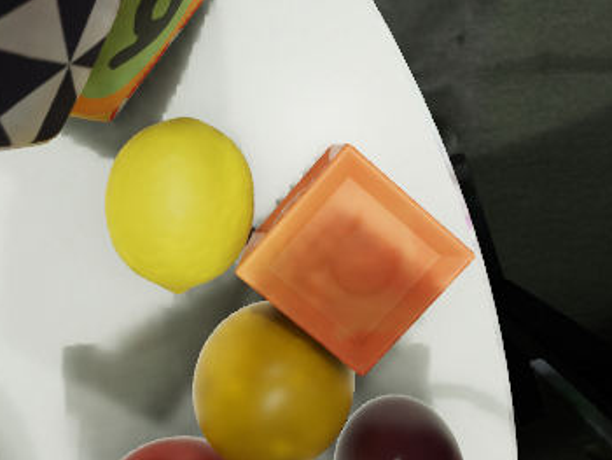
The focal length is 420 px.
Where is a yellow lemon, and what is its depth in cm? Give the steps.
Pixel: (208, 189)
Edges: (142, 278), (216, 128)
Size in the image = sqrt((216 - 142)**2 + (278 - 128)**2) = 167 px
True size ~ 5.6 cm
Distance from the camera = focal length * true size / size in the image = 420 * 5.6 / 167 = 14.1 cm
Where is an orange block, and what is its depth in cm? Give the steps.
Pixel: (310, 252)
Edges: (295, 323), (408, 194)
Size in the image = sqrt((408 - 295)**2 + (323 - 194)**2) = 171 px
True size ~ 5.3 cm
Distance from the camera = focal length * true size / size in the image = 420 * 5.3 / 171 = 13.0 cm
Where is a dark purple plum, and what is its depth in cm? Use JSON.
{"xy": [415, 457], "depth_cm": 15.1}
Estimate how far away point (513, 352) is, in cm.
85.3
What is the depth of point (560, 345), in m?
0.590
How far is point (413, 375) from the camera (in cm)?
19.2
